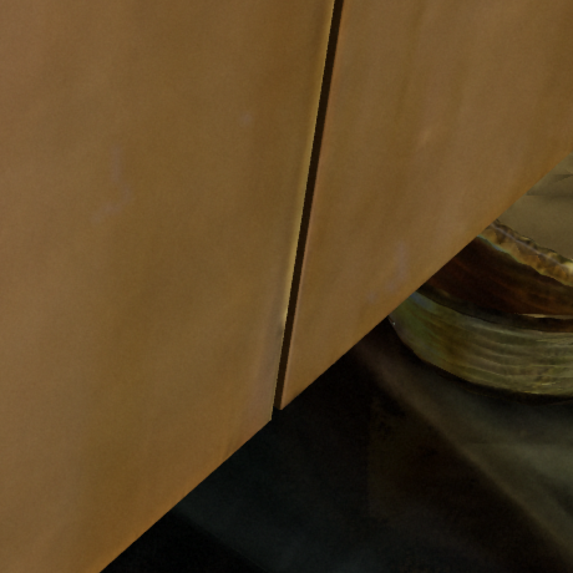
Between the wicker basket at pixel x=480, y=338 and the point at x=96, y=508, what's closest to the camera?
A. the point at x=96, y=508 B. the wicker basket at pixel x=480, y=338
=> A
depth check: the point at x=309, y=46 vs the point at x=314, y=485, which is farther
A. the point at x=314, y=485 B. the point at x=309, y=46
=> A
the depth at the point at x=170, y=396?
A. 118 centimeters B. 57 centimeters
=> B
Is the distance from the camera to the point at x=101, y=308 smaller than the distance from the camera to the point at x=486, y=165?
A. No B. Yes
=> B
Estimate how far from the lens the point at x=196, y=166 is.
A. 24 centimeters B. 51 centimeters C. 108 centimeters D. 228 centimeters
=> B
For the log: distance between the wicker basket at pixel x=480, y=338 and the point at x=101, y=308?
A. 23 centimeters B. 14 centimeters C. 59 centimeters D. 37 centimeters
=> D
